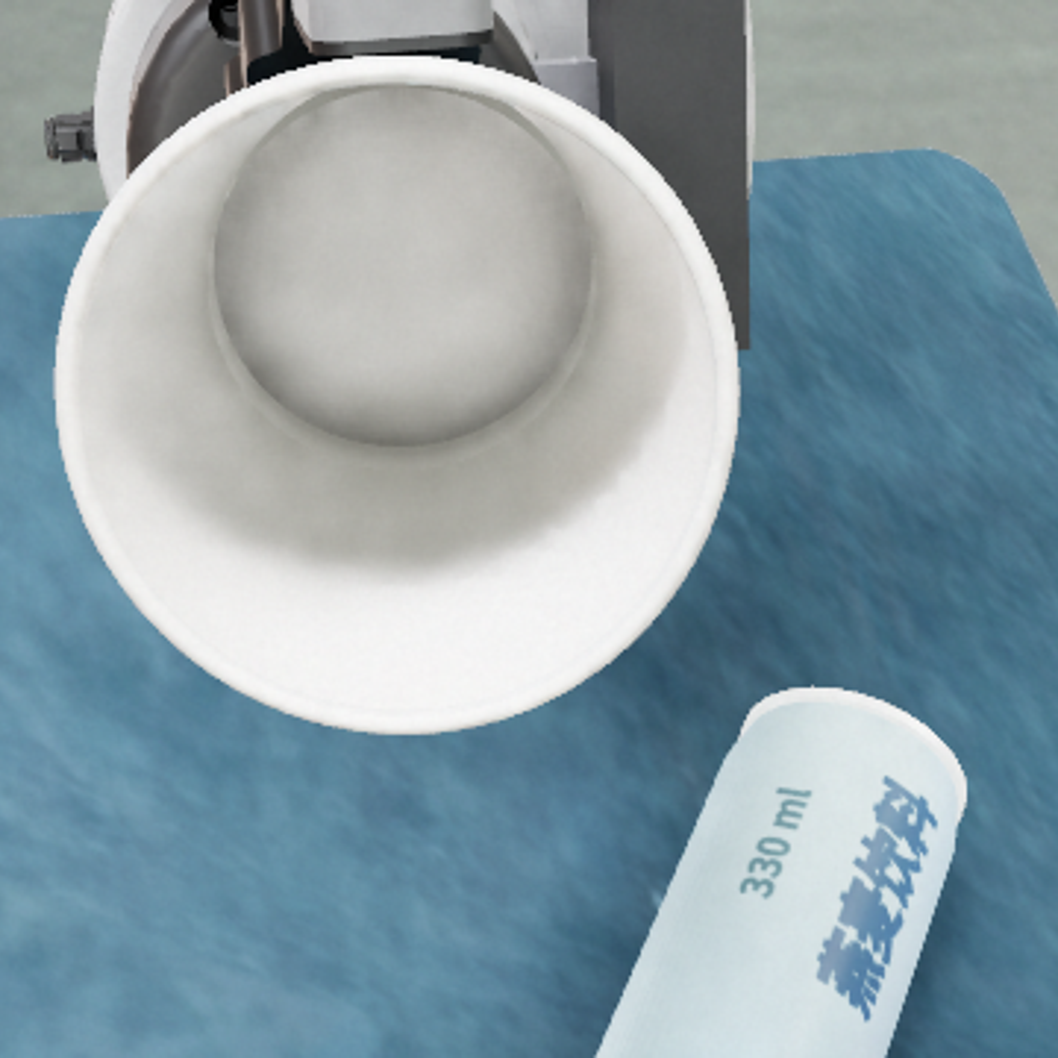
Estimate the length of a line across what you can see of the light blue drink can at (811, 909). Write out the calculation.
Actual span ≈ 5.4 cm
Opposite edges: (684, 855), (919, 956)
Span in pixels = √((919 − 684)² + (956 − 855)²) = 256 px
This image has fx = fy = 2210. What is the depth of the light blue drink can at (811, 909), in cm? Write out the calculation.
Distance from the camera = focal length × actual span / span in pixels = 2210 × 5.4 / 256 = 46.6 cm
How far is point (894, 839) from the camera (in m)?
0.473
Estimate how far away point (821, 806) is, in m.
0.472
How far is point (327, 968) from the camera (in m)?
0.507
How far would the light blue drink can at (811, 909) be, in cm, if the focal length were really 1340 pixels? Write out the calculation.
Distance from the camera = focal length × actual span / span in pixels = 1340 × 5.4 / 256 = 28.3 cm
